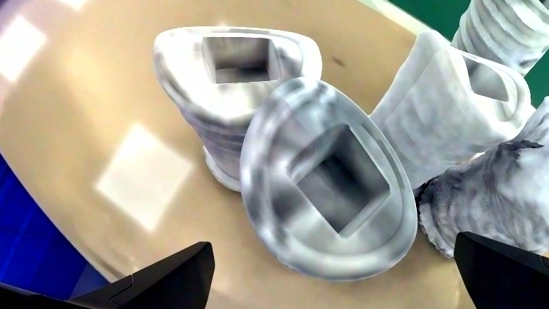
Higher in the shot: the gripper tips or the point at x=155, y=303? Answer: In the shot, the gripper tips appear higher than the point at x=155, y=303.
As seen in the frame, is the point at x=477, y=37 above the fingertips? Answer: Yep.
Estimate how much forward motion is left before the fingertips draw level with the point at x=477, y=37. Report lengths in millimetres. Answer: Something like 65 mm.
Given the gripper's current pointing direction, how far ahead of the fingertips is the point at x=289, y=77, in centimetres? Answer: Roughly 1.7 cm.
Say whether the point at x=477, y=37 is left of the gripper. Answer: Nope.
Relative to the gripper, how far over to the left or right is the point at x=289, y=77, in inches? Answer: 0.6 in to the left to line up with the point at x=289, y=77.
